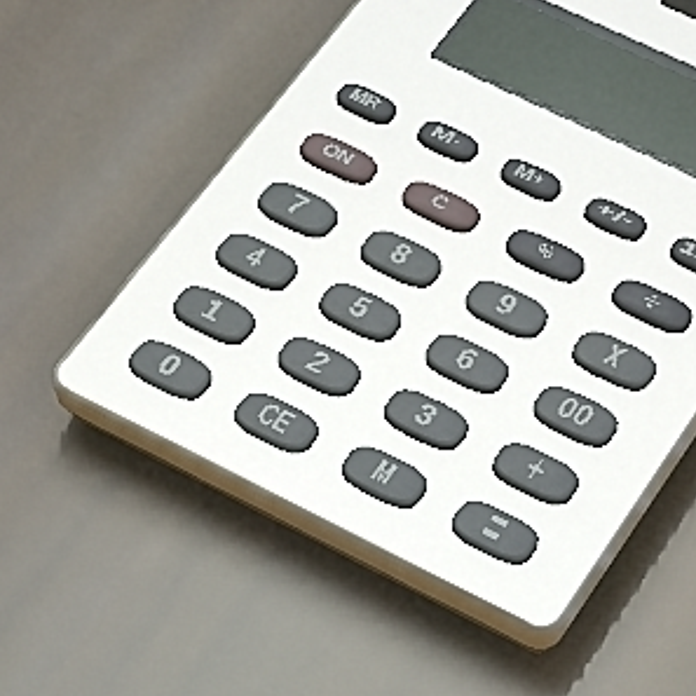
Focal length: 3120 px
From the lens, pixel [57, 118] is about 325 millimetres away.
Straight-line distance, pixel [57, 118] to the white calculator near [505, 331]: 57 millimetres.
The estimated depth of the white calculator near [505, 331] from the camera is 299 millimetres.
